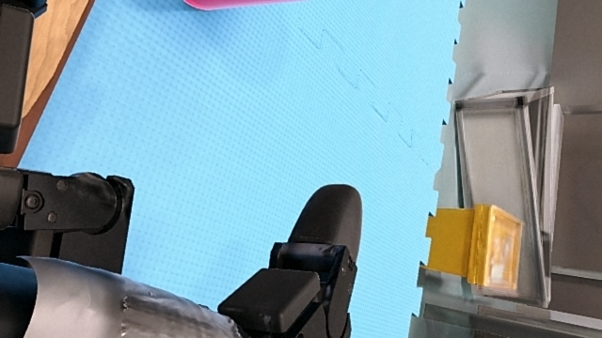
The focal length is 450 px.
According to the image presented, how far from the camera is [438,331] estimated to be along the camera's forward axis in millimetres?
1566

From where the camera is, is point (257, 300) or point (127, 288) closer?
point (127, 288)

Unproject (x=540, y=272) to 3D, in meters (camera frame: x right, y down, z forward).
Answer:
(0.818, 0.355, 1.549)

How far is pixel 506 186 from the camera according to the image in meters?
1.571

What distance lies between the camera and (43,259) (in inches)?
2.44

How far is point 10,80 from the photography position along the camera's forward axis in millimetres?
80

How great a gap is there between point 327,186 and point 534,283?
65.75 inches

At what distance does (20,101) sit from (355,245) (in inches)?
4.09

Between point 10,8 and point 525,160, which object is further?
point 525,160

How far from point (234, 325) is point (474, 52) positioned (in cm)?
191.0

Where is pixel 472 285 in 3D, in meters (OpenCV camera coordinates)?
(0.646, 0.440, 1.705)

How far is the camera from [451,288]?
1.652 metres

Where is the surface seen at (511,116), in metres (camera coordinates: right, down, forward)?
(0.704, -0.175, 1.518)

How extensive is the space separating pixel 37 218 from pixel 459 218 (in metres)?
1.333

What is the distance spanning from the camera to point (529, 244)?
1.564 meters

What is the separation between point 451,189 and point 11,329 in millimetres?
1671

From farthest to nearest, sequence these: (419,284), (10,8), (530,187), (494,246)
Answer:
(530,187)
(419,284)
(494,246)
(10,8)

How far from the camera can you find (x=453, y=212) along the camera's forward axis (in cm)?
134.6

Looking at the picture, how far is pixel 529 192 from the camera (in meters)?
1.520

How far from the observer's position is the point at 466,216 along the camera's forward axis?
4.324 ft

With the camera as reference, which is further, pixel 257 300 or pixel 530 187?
pixel 530 187

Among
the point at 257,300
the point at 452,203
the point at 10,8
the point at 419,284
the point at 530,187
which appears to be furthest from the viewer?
the point at 452,203

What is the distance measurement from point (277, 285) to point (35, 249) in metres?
0.062
